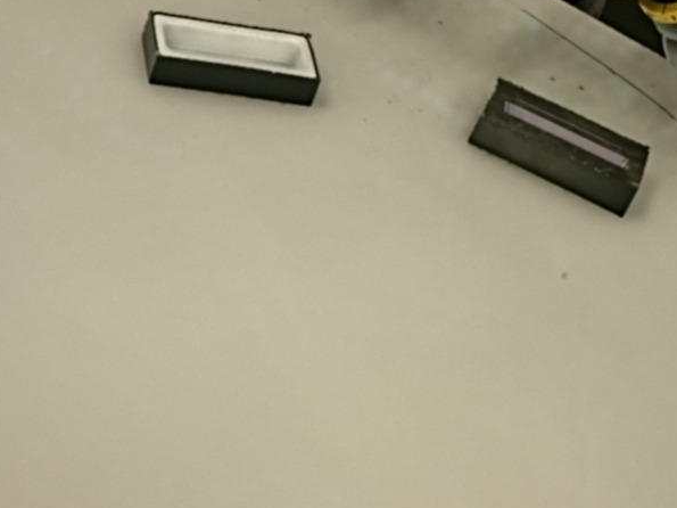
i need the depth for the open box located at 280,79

About 97 cm.

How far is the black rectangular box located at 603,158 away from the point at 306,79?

Straight line: 20 cm.

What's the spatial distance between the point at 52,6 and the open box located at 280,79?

The distance is about 15 cm.

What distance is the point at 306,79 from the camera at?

Around 97 cm.

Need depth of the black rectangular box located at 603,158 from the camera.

Somewhere near 101 cm.

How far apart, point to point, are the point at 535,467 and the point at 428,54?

About 37 cm apart.

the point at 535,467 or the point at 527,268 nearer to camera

The point at 535,467.

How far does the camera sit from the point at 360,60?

Roughly 105 cm from the viewpoint.

